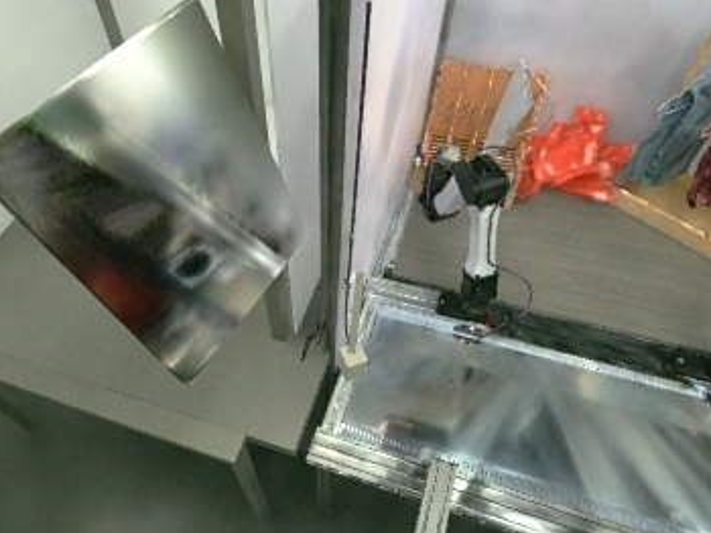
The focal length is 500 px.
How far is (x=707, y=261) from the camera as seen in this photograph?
1.655 metres

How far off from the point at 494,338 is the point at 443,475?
1.437ft

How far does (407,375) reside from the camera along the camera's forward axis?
1.346 meters

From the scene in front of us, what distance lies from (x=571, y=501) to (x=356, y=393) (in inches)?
21.47

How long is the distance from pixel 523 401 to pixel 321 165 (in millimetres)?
830

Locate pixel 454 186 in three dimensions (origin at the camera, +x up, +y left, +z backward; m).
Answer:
(0.194, -0.238, -1.373)

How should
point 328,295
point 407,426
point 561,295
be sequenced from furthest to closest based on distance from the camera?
point 561,295 > point 407,426 > point 328,295

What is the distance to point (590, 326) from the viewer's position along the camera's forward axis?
1.496 metres

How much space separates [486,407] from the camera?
1300mm

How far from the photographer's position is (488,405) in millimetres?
1304

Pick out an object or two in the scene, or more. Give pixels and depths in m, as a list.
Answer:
- magenta patterned garment [703,171]: 1.589 m
- orange file organizer [451,80]: 1.833 m
- blue garment [651,157]: 1.700 m

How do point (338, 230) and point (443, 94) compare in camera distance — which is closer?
point (338, 230)

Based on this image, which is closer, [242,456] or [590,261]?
[242,456]

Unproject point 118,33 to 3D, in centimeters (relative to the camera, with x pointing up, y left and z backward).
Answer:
(91.6, 96.1, -202.9)

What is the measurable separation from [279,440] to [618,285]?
3.532 feet

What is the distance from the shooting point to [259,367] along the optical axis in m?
1.330

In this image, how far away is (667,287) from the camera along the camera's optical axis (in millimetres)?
1583

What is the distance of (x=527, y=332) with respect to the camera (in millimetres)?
1453
